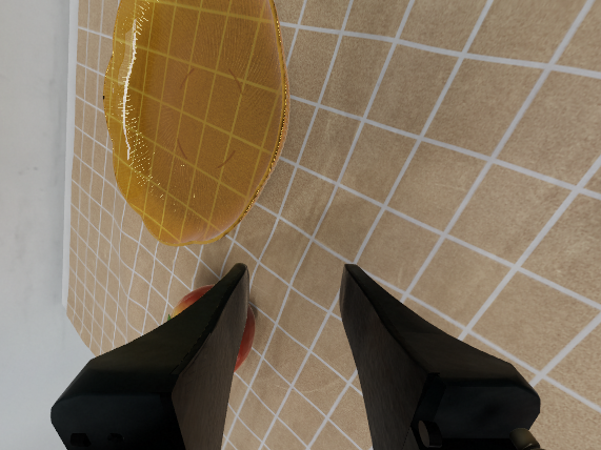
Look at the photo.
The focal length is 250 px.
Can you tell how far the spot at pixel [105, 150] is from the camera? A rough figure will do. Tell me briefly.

That's 36cm.

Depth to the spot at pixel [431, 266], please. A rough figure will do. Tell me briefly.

Somewhere near 16cm.

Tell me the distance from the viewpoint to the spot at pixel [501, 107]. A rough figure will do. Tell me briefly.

Roughly 13cm.

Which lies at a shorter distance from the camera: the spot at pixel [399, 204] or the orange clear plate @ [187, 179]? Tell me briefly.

The spot at pixel [399, 204] is the nearer one.

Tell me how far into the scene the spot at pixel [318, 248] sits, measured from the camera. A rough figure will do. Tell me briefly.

Close to 20cm.

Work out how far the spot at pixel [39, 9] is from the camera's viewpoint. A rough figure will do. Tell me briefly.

Estimated at 33cm.

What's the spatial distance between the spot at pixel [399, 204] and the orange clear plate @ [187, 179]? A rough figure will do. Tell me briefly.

Roughly 22cm.

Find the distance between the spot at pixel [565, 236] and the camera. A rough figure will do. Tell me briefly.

The depth is 13cm.

